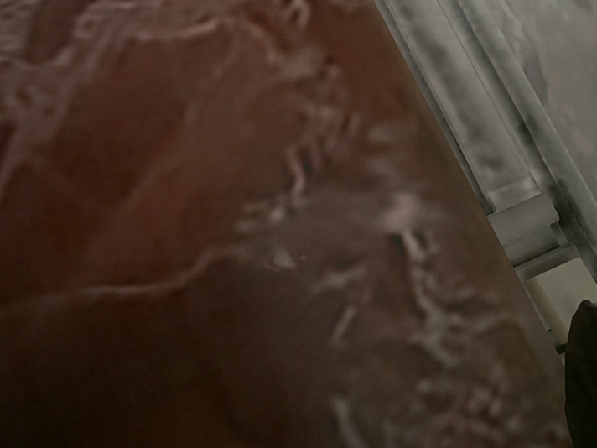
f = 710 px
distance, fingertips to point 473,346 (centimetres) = 13
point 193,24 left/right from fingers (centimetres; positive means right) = -3
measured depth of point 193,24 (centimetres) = 23
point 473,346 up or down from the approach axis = down
